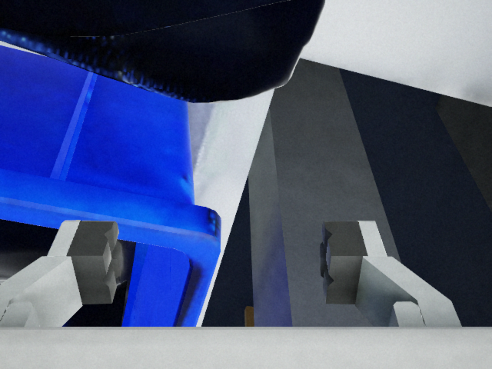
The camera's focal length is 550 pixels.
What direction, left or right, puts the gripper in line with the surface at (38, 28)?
Left.

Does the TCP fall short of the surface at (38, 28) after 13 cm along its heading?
Yes.

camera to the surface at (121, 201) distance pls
29.5 cm.

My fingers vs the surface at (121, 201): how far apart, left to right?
Left by 6.0 cm.

